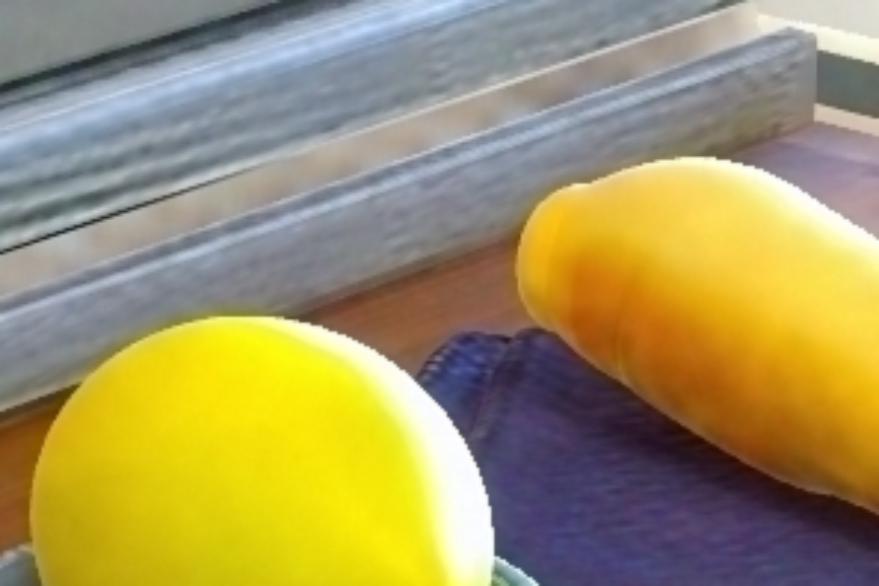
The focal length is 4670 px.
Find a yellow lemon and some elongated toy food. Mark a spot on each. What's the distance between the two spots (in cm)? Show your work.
Yellow lemon: pixel (253, 522), depth ≈ 43.0 cm
Elongated toy food: pixel (732, 321), depth ≈ 54.4 cm
Difference in the image plane ≈ 6.2 cm
Depth difference = 54.4 - 43.0 = 11.4 cm
Total distance = √(difference in the image plane² + depth difference²) = √(6.2² + 11.4²) = 13.0 cm
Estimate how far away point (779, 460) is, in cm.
54.5
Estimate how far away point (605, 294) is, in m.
0.560
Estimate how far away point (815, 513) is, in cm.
54.6
